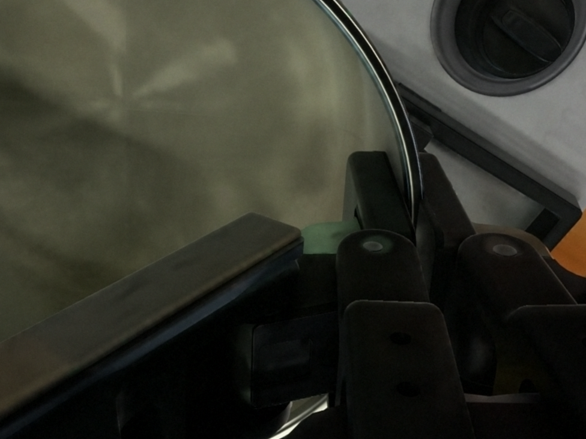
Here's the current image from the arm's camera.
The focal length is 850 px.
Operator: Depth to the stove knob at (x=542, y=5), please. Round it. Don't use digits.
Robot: Twenty-five centimetres.
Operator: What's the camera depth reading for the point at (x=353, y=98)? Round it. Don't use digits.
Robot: Twenty centimetres.
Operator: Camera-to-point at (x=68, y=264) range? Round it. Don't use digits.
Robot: Twenty-two centimetres.
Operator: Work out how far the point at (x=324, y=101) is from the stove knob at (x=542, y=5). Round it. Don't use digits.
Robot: Nine centimetres.
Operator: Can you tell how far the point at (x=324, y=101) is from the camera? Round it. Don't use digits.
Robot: Twenty centimetres.
